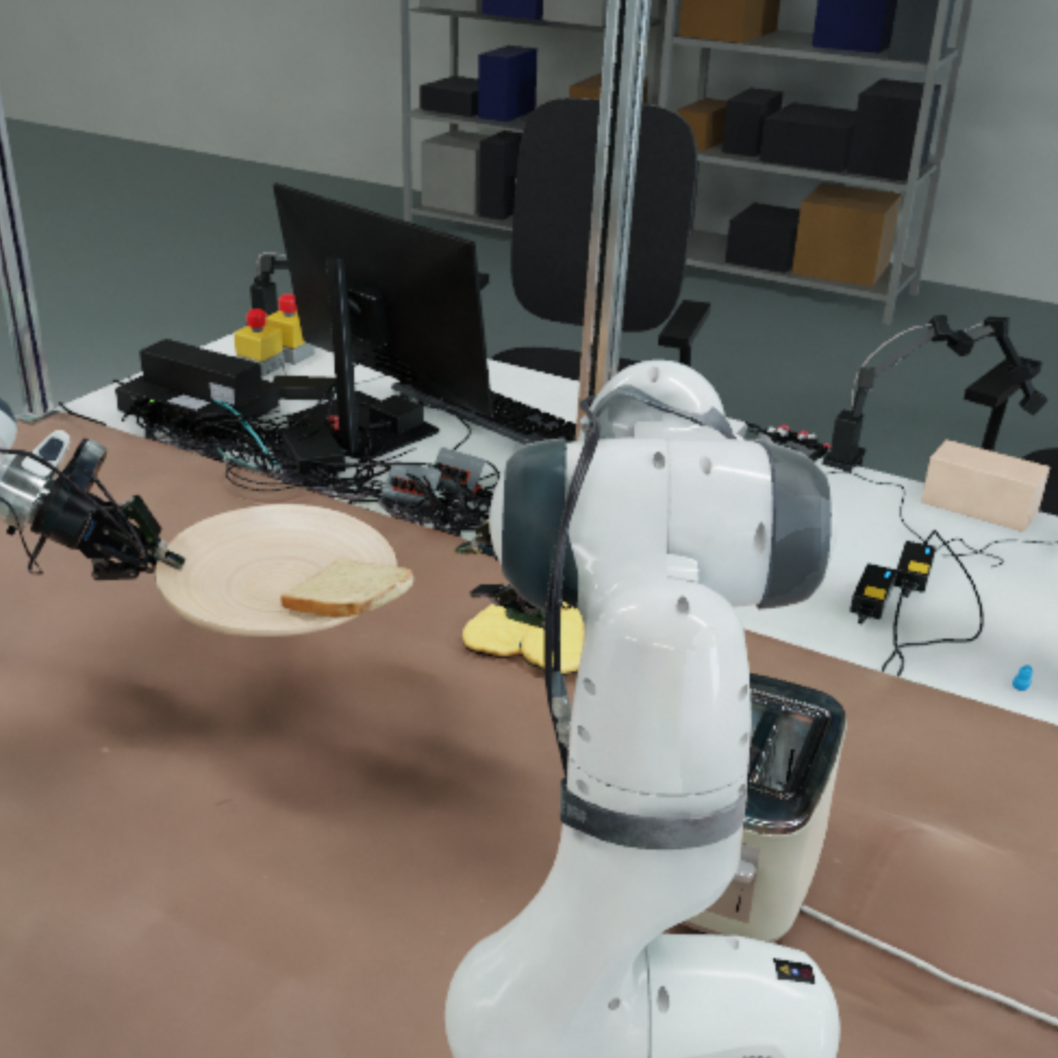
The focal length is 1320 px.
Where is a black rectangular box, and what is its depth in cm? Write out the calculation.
Position in the image: (164, 370)
Edge pixels: (143, 375), (273, 409)
Span in pixels = sqrt((273 - 143)**2 + (409 - 375)**2) = 134 px
True span ~ 25.4 cm
Distance = focal length * true span / span in pixels = 1320 * 25.4 / 134 = 250.2 cm
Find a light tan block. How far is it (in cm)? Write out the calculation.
Position in the image: (1011, 500)
Edge pixels: (927, 470), (1040, 500)
Span in pixels = sqrt((1040 - 927)**2 + (500 - 470)**2) = 117 px
True span ~ 18.5 cm
Distance = focal length * true span / span in pixels = 1320 * 18.5 / 117 = 208.7 cm
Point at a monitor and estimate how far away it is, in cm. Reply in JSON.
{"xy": [387, 268], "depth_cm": 228.0}
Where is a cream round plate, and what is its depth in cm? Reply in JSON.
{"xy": [287, 539], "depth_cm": 176.4}
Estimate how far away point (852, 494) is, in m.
2.309
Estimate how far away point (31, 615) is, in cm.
191.4
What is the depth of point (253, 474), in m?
2.307
